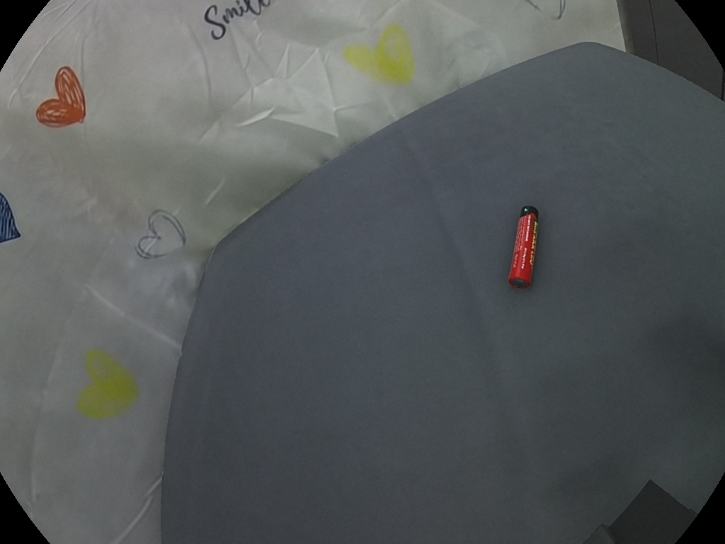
> Could you figure out which of the red battery at (525, 231) and the surface at (175, 394) is farther away? Answer in JSON.
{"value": "surface at (175, 394)"}
> For my depth test, please say which of the surface at (159, 229) and the surface at (147, 386) is the farther object. Answer in JSON.
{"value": "surface at (159, 229)"}
> dist the surface at (175, 394) to the red battery at (525, 231) (centimeters)? No need to be exact. Answer in JSON.
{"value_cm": 33}
